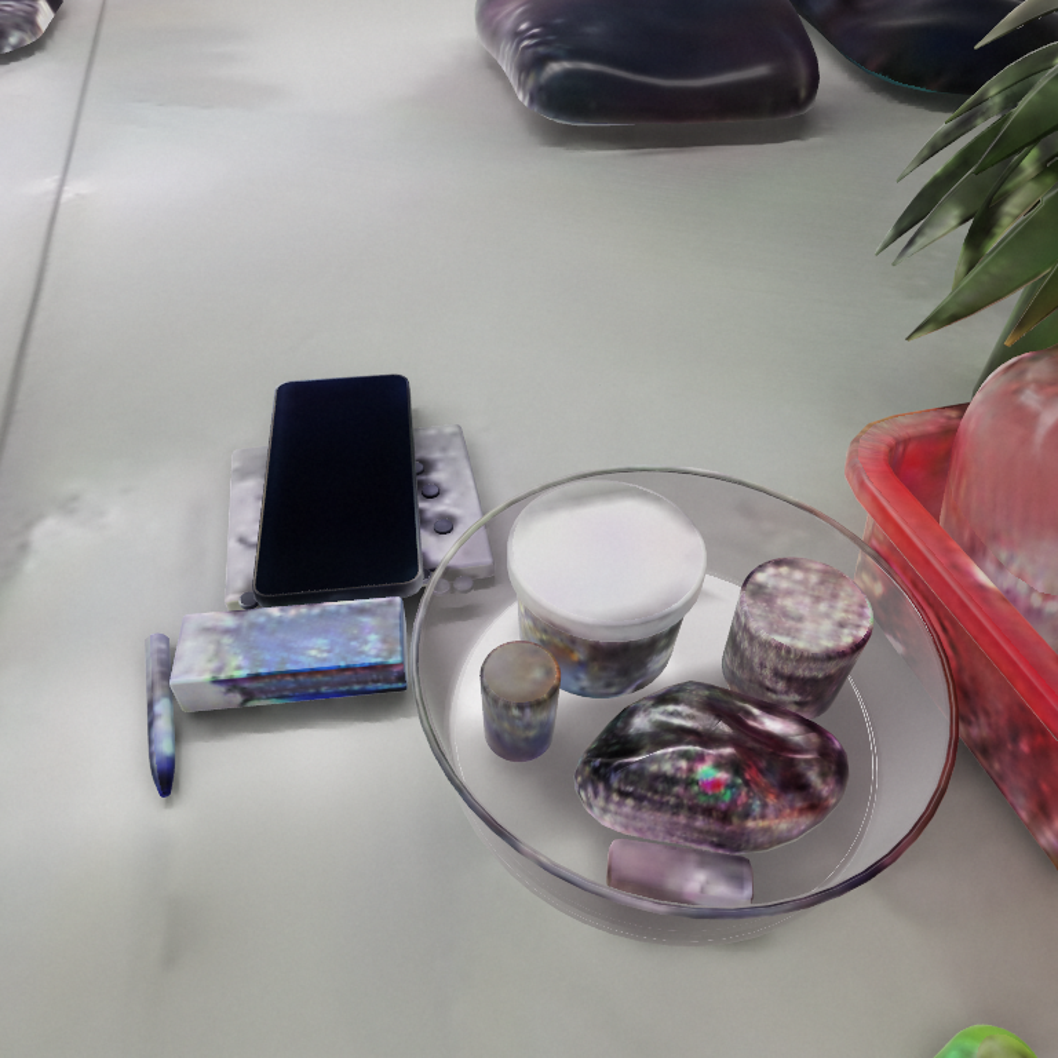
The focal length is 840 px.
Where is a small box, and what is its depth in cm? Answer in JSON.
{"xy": [244, 648], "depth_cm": 34.7}
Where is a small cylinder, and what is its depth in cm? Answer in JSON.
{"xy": [522, 685], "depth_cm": 30.8}
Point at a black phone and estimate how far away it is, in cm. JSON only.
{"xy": [351, 536], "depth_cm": 39.5}
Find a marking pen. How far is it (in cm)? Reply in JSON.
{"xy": [160, 768], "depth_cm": 32.4}
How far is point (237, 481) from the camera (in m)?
0.434
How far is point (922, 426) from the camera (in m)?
0.364
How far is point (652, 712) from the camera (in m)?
0.319
